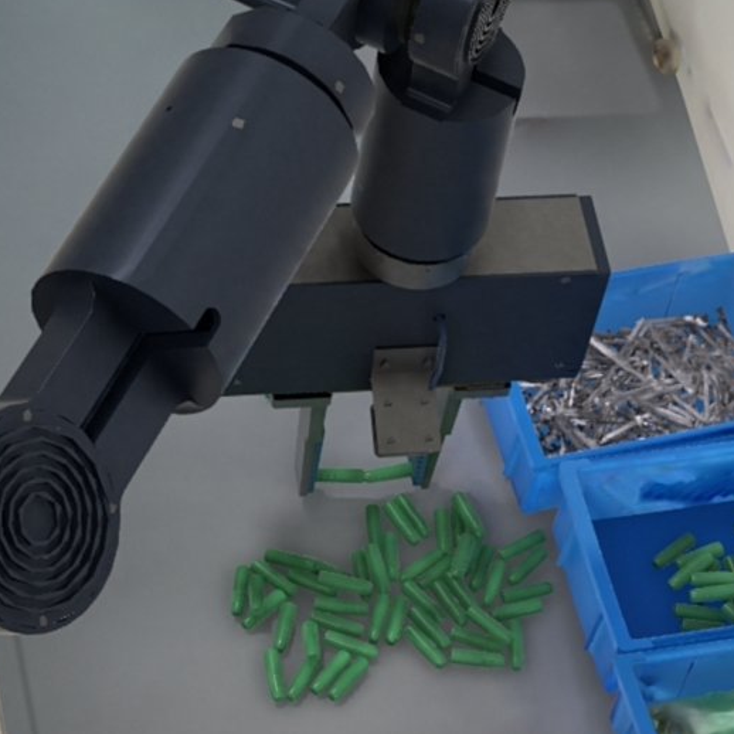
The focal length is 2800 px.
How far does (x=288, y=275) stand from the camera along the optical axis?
3.124 ft

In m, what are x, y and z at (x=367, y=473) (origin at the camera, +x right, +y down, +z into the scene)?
(0.000, 0.049, 1.272)

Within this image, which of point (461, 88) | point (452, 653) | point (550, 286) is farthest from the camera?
point (452, 653)

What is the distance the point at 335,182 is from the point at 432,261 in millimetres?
158

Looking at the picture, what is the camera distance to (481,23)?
101.3cm

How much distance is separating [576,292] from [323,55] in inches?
8.76

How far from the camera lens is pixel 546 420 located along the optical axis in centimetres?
131.4

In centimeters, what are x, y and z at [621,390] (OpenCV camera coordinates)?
(12.0, 1.1, 132.0)

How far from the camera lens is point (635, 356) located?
1336mm

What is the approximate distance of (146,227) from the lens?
91.7 cm

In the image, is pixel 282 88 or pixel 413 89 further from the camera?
pixel 413 89

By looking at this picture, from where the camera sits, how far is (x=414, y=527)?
1.276 m

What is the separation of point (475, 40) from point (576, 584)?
0.330 meters

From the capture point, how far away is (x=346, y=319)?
1144 millimetres

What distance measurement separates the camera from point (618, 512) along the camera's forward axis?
4.243ft

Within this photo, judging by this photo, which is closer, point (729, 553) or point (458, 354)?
point (458, 354)

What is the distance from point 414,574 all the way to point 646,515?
119 millimetres

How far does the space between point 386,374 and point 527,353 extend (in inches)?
2.41

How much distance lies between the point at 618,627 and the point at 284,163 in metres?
0.348

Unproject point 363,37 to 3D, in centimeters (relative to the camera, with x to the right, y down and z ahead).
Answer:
(-0.1, -12.0, 102.4)

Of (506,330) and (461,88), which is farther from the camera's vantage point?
(506,330)

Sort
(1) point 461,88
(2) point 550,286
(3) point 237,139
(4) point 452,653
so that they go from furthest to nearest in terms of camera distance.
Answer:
(4) point 452,653 > (2) point 550,286 > (1) point 461,88 > (3) point 237,139

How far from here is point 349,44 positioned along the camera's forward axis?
40.33 inches
